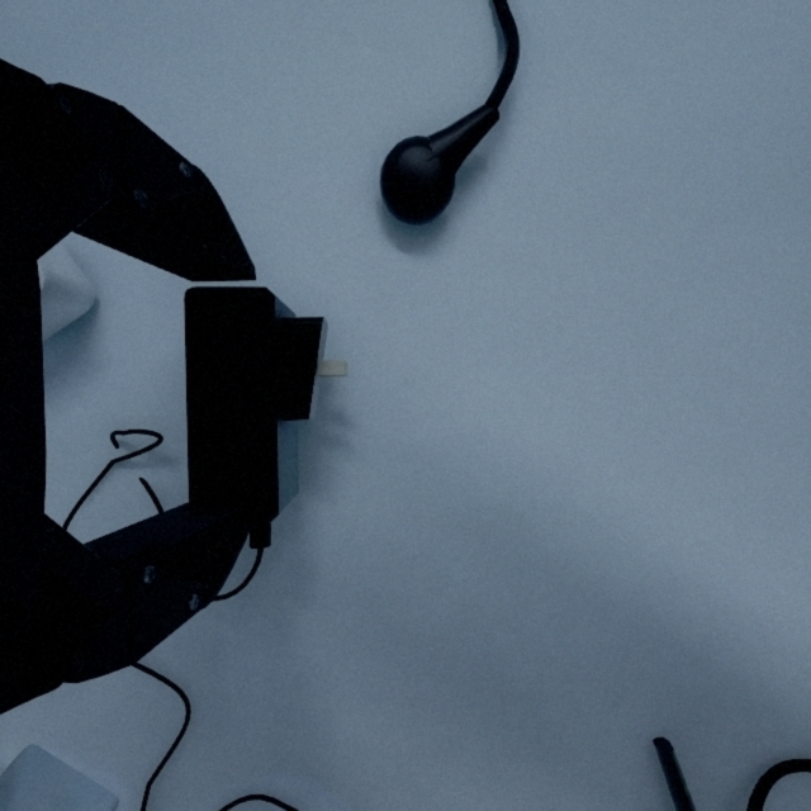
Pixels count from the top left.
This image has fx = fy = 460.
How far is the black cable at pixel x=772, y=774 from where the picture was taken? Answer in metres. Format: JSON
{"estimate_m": 0.23}
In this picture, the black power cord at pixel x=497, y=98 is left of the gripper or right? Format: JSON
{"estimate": "right"}
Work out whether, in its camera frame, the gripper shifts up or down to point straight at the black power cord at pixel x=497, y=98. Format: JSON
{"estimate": "up"}
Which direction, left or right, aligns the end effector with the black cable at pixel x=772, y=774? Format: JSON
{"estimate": "right"}
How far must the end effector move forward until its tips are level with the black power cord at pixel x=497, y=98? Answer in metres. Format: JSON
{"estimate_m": 0.02}
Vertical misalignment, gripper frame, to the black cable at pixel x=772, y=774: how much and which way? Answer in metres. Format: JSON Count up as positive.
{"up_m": -0.19}
